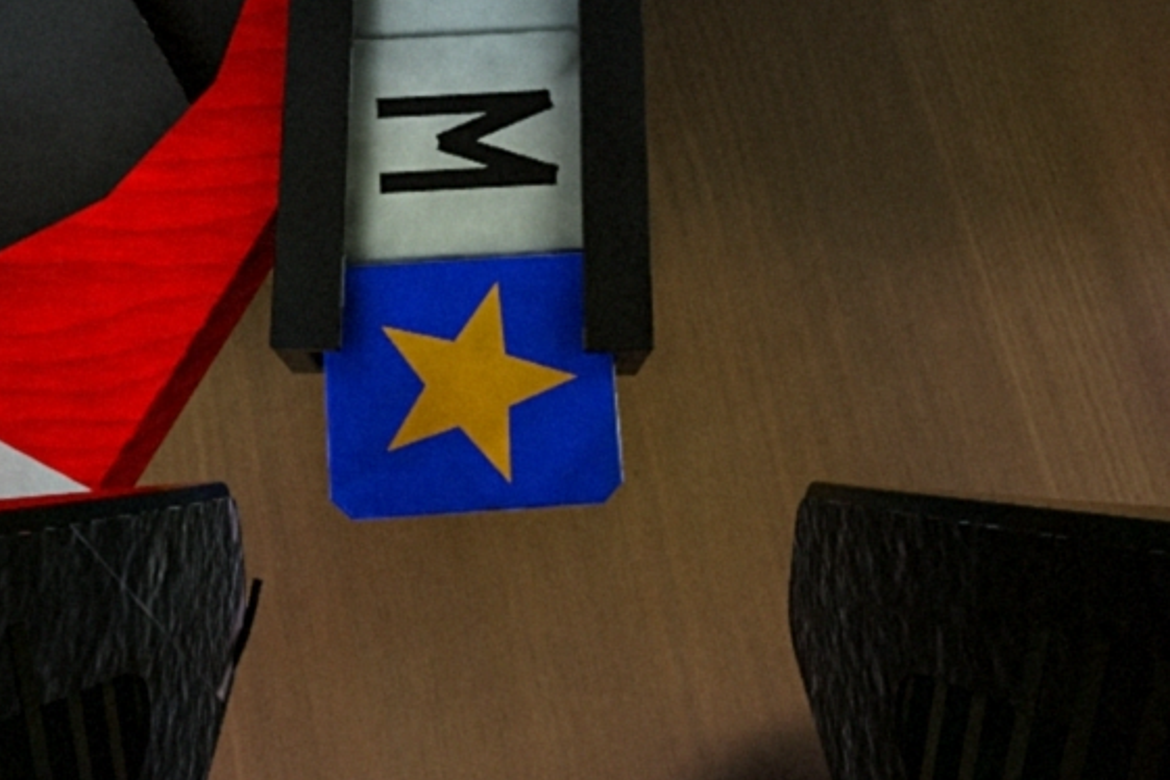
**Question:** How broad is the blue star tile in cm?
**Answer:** Around 3.4 cm.

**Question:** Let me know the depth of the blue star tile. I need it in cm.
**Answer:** Around 11.1 cm.

